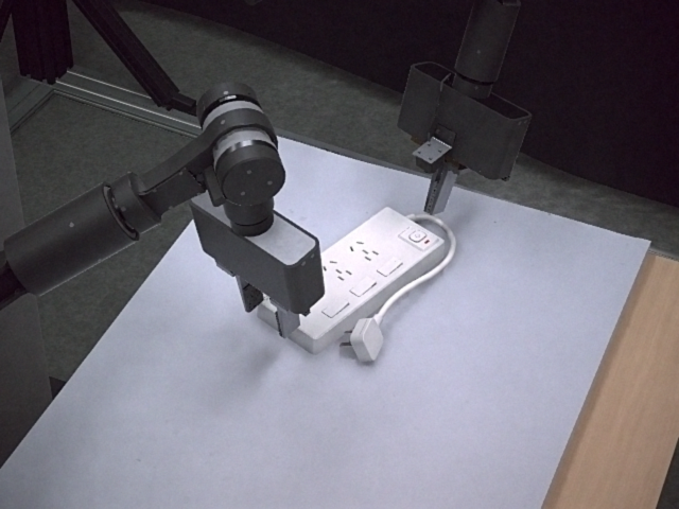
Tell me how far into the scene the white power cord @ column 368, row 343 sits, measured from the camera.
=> roughly 1.47 m
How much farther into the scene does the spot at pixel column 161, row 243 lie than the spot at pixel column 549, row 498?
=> roughly 1.19 m
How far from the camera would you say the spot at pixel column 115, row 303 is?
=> roughly 2.45 m
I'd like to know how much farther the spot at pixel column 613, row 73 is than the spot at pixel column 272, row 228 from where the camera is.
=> roughly 1.15 m
